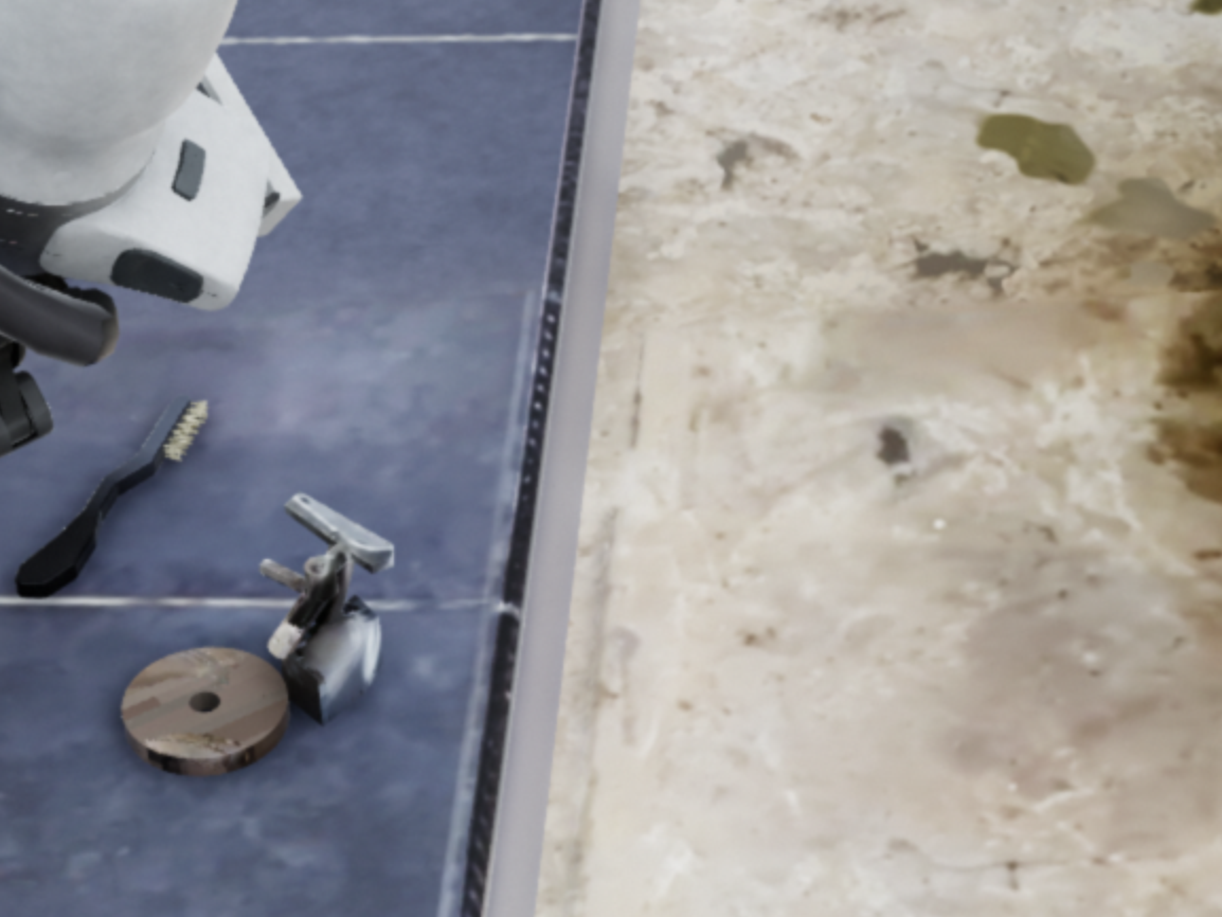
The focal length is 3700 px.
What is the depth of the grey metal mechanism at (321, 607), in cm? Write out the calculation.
Physical size ≈ 7.9 cm
Edge pixels: (310, 715), (332, 510)
Apparent size = √((332 − 310)² + (715 − 510)²) = 206 px
Depth = focal length × physical size / apparent size = 3700 × 7.9 / 206 = 141.9 cm
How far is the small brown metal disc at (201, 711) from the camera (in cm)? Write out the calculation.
Physical size ≈ 6.3 cm
Edge pixels: (123, 722), (287, 701)
Apparent size = √((287 − 123)² + (722 − 701)²) = 165 px
Depth = focal length × physical size / apparent size = 3700 × 6.3 / 165 = 141.3 cm
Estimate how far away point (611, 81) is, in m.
1.91
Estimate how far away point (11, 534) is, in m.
1.53
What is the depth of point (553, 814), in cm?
162.7
